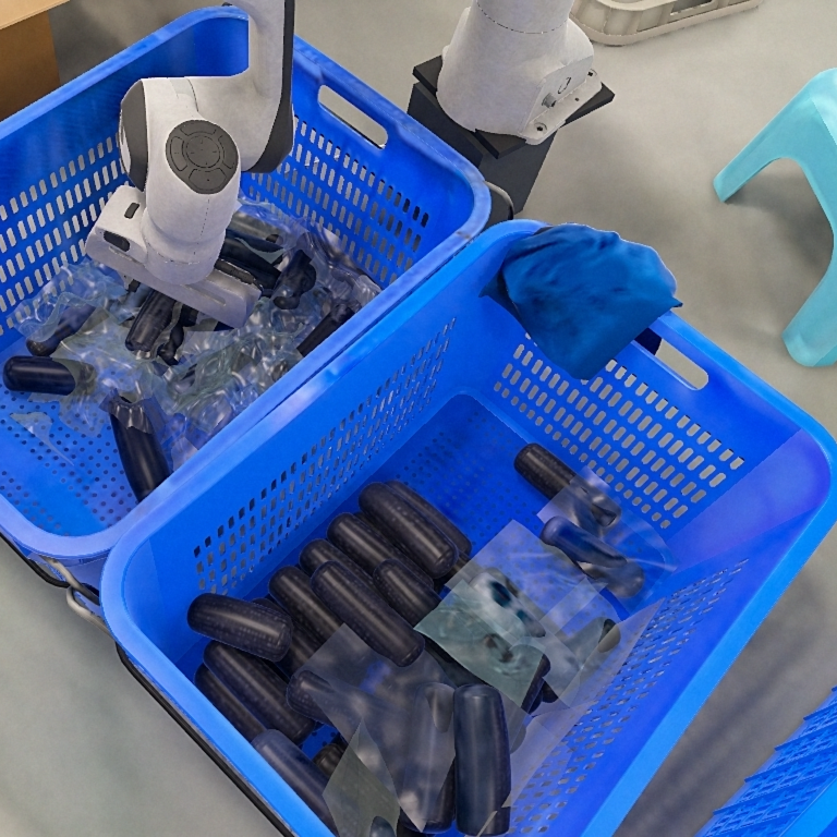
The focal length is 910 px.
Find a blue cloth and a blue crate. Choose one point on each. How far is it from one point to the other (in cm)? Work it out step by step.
Blue cloth: pixel (617, 296), depth: about 88.3 cm
Blue crate: pixel (55, 532), depth: about 102.9 cm
Offset in the image plane: about 63.7 cm
Depth offset = 102.9 - 88.3 = 14.6 cm
Distance = sqrt(offset in the image plane^2 + depth offset^2) = sqrt(63.7^2 + 14.6^2) = 65.4 cm
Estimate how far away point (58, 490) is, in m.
1.053
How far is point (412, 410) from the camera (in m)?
1.078
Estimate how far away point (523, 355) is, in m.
1.066
